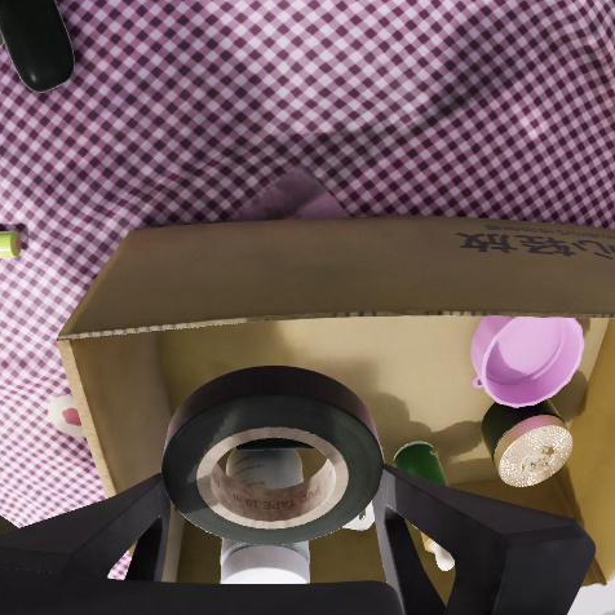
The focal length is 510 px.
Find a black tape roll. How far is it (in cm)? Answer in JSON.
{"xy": [235, 508], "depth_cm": 15.2}
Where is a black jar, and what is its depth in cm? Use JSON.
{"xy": [501, 414], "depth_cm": 29.8}
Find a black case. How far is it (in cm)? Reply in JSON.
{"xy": [16, 18], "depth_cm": 17.3}
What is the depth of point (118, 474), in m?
0.207
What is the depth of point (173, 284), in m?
0.187
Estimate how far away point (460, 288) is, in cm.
16.9
